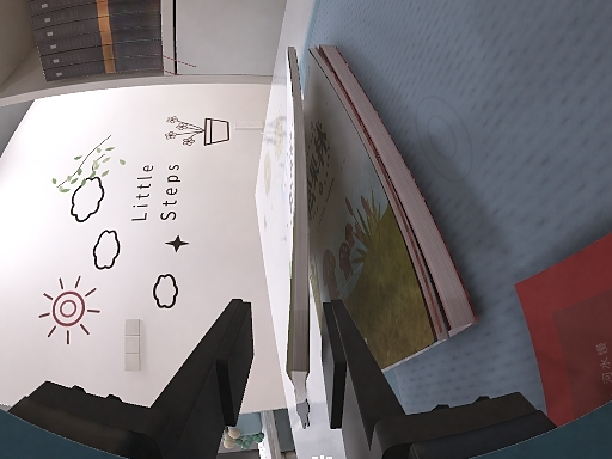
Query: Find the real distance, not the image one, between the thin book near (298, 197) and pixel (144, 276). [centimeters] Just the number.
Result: 155.9
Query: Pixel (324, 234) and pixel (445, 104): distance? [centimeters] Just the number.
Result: 14.6
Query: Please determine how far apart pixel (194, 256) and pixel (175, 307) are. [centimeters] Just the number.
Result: 29.6
